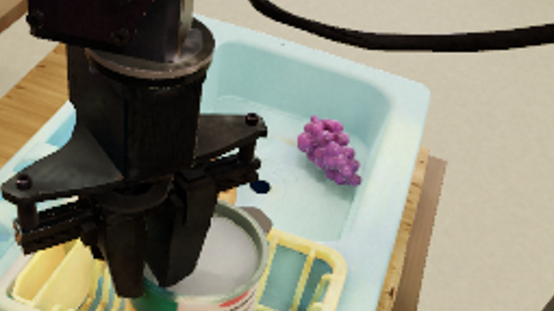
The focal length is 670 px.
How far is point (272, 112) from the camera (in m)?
0.623
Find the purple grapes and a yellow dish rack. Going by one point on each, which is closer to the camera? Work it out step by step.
Purple grapes: pixel (333, 142), depth ≈ 54.5 cm
Yellow dish rack: pixel (61, 275), depth ≈ 38.4 cm
Depths: 38.4 < 54.5
Closer: yellow dish rack
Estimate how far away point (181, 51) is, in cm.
20.2
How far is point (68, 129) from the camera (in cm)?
49.5
